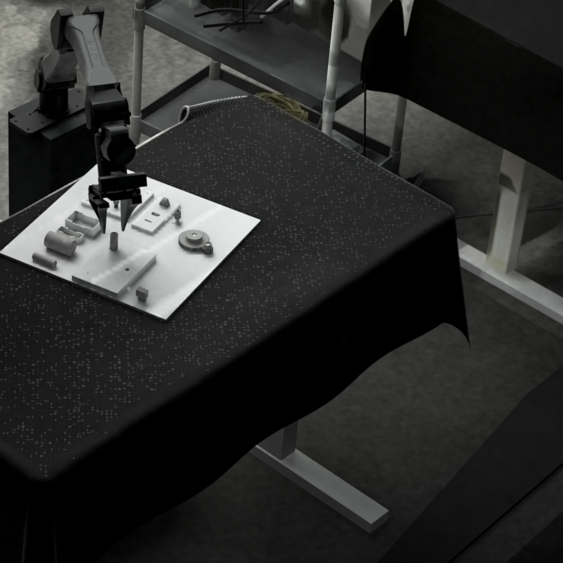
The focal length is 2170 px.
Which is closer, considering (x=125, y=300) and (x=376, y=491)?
(x=125, y=300)

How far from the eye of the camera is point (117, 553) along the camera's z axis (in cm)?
478.3

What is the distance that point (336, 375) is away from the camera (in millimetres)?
4420

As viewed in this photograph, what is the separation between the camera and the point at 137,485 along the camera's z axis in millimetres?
4050

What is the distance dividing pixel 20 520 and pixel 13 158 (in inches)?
44.58

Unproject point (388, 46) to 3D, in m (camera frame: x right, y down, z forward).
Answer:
(0.266, -0.586, 5.397)

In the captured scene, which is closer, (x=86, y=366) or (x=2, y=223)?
(x=86, y=366)

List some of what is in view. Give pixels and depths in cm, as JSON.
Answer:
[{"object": "large grey cylinder", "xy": [56, 240], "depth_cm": 429.7}, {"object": "large grey gear", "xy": [200, 238], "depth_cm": 435.3}]

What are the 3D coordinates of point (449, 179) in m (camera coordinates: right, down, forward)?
(0.466, -0.282, 6.000)

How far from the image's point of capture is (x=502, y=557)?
191.33 inches

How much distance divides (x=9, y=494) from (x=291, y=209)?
37.80 inches

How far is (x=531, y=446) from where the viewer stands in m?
5.141

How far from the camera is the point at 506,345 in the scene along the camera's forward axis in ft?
17.874

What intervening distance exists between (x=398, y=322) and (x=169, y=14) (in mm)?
1489

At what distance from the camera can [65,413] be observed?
12.965 ft

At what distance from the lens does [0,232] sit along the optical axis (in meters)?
4.363

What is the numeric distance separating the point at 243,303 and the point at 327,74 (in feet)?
4.686

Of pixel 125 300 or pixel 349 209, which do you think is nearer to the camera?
pixel 125 300
